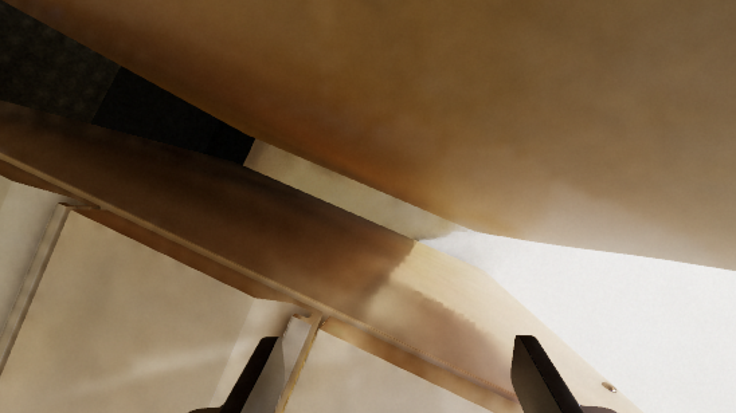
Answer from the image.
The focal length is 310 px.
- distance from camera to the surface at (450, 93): 9 cm.
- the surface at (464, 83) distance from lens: 8 cm.
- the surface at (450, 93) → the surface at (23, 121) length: 40 cm.
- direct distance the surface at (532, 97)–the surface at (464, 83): 2 cm.
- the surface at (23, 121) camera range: 30 cm.
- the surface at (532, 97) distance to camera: 7 cm.
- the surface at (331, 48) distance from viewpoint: 10 cm.
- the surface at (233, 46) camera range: 14 cm.
